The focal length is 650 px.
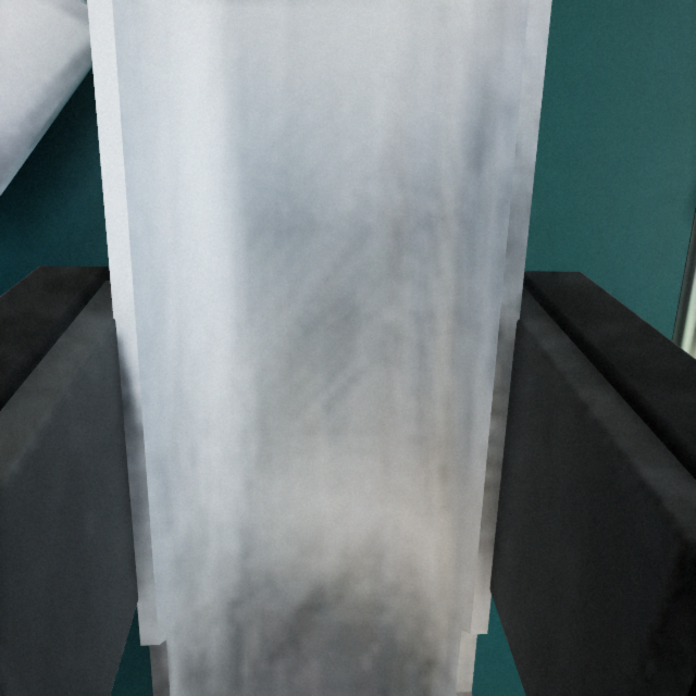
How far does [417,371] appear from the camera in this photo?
65 mm

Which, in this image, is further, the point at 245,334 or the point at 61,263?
the point at 61,263

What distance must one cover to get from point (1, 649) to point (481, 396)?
0.04m

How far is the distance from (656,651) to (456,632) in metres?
0.04

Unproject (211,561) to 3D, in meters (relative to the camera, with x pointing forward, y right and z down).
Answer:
(0.069, -0.014, 0.023)

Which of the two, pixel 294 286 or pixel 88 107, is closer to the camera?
pixel 294 286

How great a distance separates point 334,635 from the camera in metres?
0.07

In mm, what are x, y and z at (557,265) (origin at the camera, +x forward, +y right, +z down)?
(179, 58, -23)

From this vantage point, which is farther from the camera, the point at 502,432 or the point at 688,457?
the point at 502,432

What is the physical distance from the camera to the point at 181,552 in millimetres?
65

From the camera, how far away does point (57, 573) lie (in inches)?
1.57

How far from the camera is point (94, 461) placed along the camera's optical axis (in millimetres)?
47

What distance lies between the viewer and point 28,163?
15.9 centimetres

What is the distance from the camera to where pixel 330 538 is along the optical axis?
0.07 meters

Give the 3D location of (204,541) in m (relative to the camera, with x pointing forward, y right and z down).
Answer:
(0.068, -0.015, 0.020)

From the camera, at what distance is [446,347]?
0.206ft

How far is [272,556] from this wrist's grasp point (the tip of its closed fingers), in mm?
18

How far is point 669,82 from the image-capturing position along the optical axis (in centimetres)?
16.1

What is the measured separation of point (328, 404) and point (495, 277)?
0.02m

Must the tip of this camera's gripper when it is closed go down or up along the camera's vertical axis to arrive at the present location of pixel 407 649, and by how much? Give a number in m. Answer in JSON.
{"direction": "down", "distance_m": 0.029}

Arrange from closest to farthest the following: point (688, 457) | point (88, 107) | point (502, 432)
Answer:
1. point (688, 457)
2. point (502, 432)
3. point (88, 107)

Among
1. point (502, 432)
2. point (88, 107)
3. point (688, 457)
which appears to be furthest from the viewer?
point (88, 107)

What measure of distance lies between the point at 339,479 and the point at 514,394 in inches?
0.89

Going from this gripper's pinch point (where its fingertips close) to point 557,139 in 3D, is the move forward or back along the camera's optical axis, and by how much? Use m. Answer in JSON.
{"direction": "forward", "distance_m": 0.097}

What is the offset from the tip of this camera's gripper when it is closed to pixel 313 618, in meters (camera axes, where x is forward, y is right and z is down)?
(0.006, -0.001, 0.025)

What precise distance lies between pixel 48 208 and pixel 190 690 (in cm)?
13.2

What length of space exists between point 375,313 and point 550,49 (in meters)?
0.12
